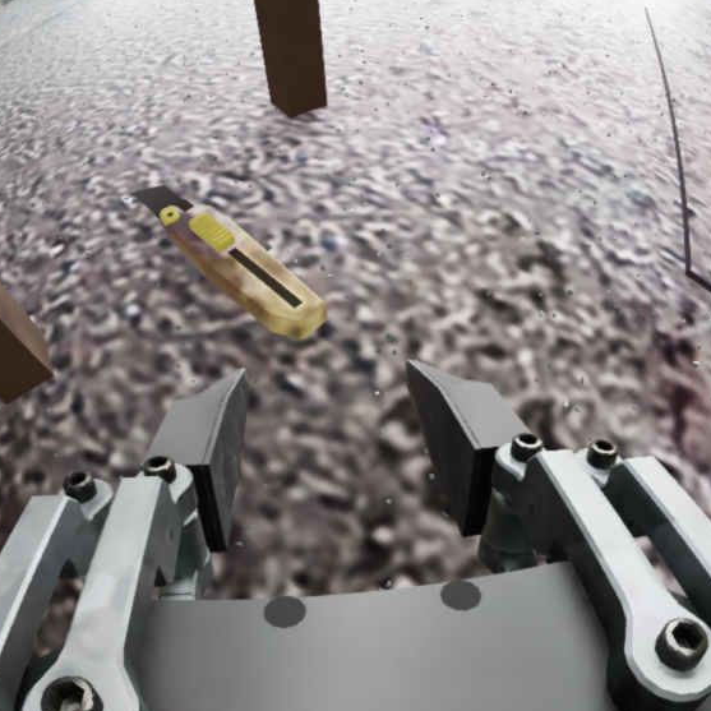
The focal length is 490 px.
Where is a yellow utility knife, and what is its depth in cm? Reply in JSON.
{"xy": [295, 300], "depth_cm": 19.1}
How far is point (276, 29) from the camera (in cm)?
22.6
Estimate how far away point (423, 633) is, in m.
0.04
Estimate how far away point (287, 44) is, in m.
0.23
